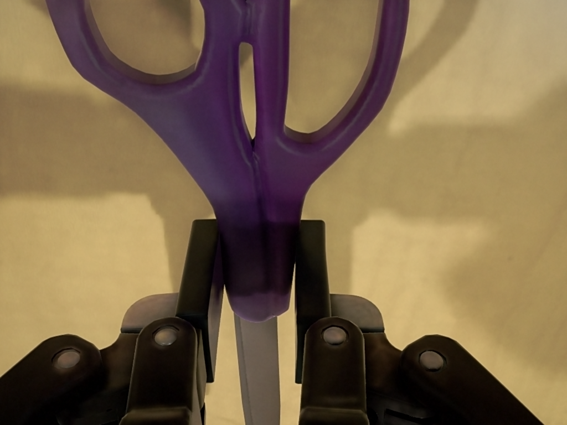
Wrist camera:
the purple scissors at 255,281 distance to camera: 172 mm
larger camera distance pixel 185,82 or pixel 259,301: pixel 259,301
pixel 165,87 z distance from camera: 139 mm
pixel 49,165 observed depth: 203 mm
